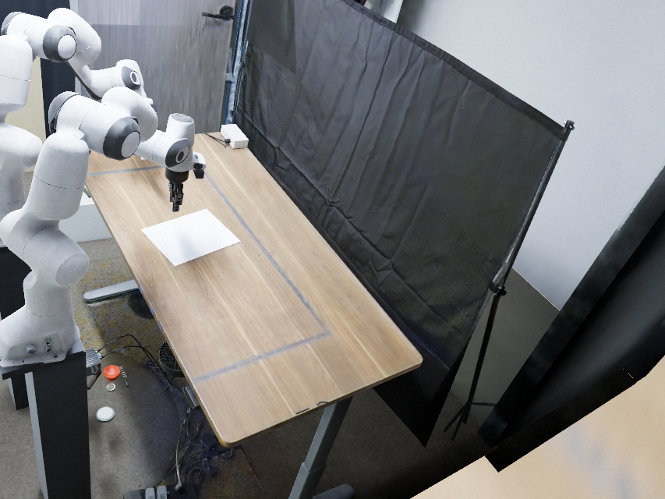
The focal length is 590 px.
[request] Give the depth of the white paper near (193, 234) relative to the camera. Answer in cm. Roughly is fine. Just the number.
[reply] 218
[request] From where this photo was taken, how far away is pixel (139, 283) (cm)? Roughly is fine. Just the number.
[reply] 194
[request] Work out whether pixel (530, 359) or pixel (401, 303) is the more distant one.
[reply] pixel (530, 359)
[request] From this vantage point, how far off is the white power socket box near (231, 137) (cm)? Roughly is fine. Just the number.
[reply] 267
